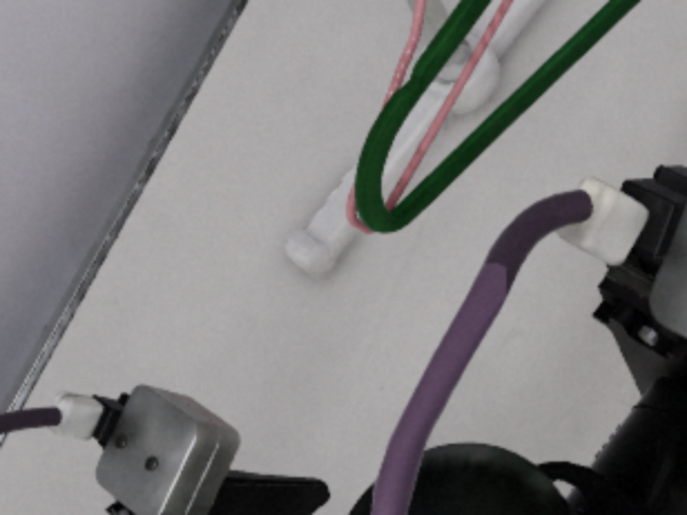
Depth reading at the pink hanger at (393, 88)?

That's 56.9 cm.

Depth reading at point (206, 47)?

That's 119.2 cm.

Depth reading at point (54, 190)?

That's 110.4 cm.

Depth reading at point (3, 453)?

That's 102.7 cm.

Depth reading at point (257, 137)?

That's 106.2 cm.

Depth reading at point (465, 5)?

That's 52.6 cm.

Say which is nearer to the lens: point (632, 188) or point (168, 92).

point (632, 188)

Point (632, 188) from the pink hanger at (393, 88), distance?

Straight line: 27.4 cm.

